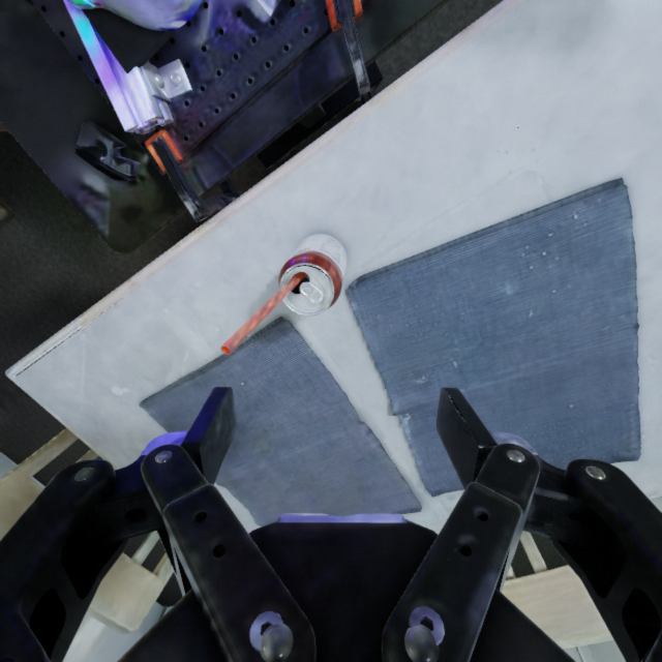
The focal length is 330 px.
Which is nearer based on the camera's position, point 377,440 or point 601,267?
point 601,267

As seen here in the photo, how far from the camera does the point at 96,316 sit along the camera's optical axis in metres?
0.51

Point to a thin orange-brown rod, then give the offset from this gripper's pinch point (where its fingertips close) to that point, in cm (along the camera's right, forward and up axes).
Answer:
(256, 322), offset (-6.4, 12.0, 3.4)

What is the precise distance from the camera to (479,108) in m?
0.34

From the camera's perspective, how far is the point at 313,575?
0.07 meters

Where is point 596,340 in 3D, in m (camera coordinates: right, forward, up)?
(0.354, 0.441, -0.013)

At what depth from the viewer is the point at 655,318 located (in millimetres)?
423

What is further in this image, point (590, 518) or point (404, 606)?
point (590, 518)

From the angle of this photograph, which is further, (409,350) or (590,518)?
(409,350)

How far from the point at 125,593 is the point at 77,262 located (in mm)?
1169

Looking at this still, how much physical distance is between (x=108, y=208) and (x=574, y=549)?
56.9 cm

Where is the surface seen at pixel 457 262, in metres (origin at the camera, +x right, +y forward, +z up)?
(0.159, 0.415, 0.086)

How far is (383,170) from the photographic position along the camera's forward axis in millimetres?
380

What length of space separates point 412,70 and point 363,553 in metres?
0.42

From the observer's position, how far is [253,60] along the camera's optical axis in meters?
0.35

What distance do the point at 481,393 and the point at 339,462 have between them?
0.889ft

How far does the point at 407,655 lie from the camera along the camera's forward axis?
1.94 inches

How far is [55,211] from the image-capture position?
122.3cm
